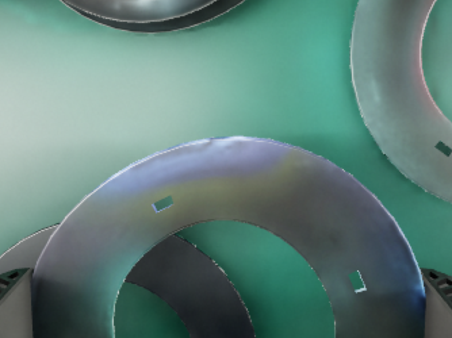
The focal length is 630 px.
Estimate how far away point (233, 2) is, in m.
0.183
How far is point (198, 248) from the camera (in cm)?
19.5
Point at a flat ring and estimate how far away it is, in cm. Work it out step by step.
Position in the image: (390, 269)
Edge pixels: (31, 289), (423, 289)
Apparent size = 423 - 31 = 392 px
Physical size ~ 9.5 cm
Distance = focal length * physical size / apparent size = 630 * 9.5 / 392 = 15.3 cm
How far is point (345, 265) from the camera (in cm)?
14.8
